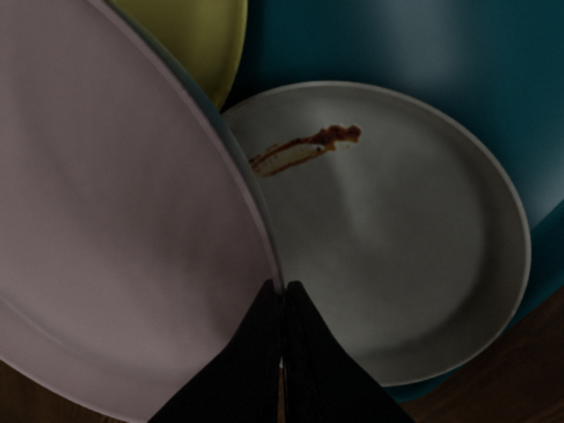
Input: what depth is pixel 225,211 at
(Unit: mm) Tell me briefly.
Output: 102 mm from the camera.
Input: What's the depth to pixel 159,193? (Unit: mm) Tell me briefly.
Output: About 106 mm from the camera.
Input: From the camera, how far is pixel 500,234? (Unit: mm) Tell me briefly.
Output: About 161 mm.
